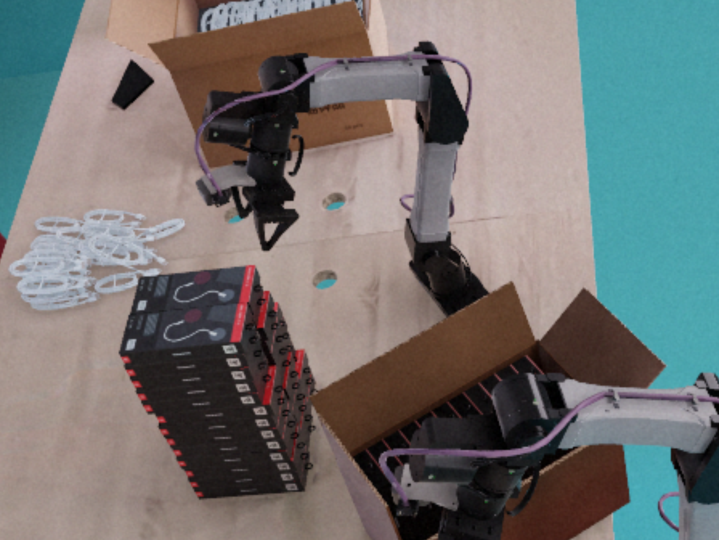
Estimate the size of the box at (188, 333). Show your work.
True size ≈ 19.4 cm
Edge pixels: (122, 340), (254, 327)
Apparent size = √((254 − 122)² + (340 − 327)²) = 133 px
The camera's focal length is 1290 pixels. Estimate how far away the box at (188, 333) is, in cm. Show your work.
Depth = focal length × true size ÷ apparent size = 1290 × 19.4 ÷ 133 = 188.2 cm
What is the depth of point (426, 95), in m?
1.917
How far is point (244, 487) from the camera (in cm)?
209.2
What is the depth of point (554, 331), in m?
1.933
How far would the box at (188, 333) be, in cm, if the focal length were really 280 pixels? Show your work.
Depth = focal length × true size ÷ apparent size = 280 × 19.4 ÷ 133 = 40.8 cm
